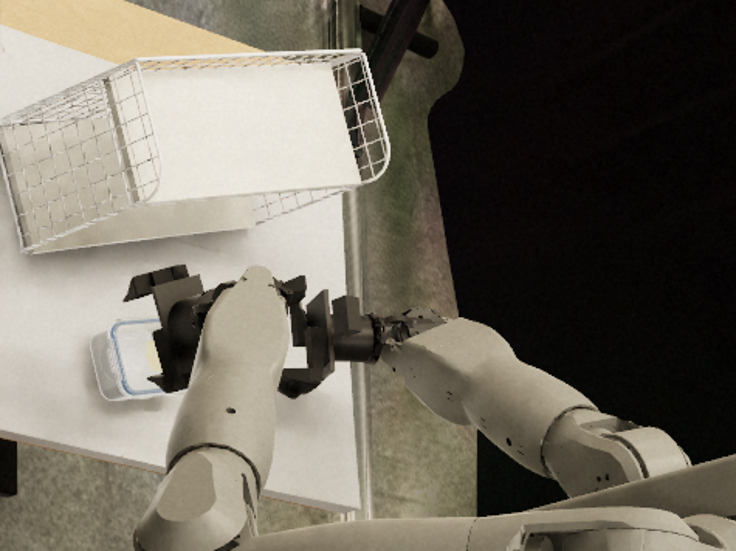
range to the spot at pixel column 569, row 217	4.6 m
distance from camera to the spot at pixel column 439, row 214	5.1 m
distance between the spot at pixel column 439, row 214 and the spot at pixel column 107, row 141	1.6 m
